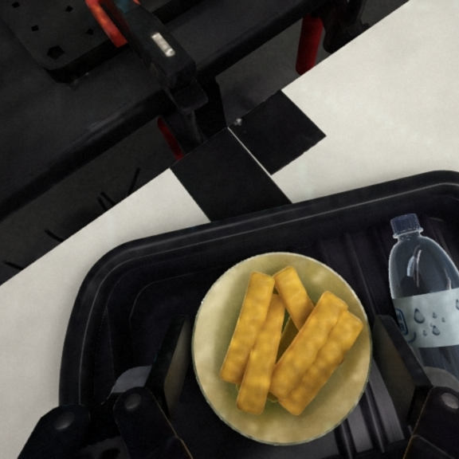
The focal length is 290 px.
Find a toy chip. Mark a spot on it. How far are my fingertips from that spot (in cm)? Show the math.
Where the fingertips would meet: pixel (279, 311), depth ≈ 15.0 cm
Toy chip: pixel (262, 287), depth ≈ 13.9 cm
Forward = object depth - fingertip depth = 13.9 - 15.0 = -1.1 cm
Right of the fingertips ≈ -0.9 cm
Down from the fingertips ≈ -1.4 cm
Distance = √(forward² + right² + down²) = √((-1.1)² + (-0.9)² + (-1.4)²) = 2.0 cm
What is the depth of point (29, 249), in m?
0.981
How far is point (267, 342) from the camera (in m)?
0.137
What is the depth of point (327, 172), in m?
0.199
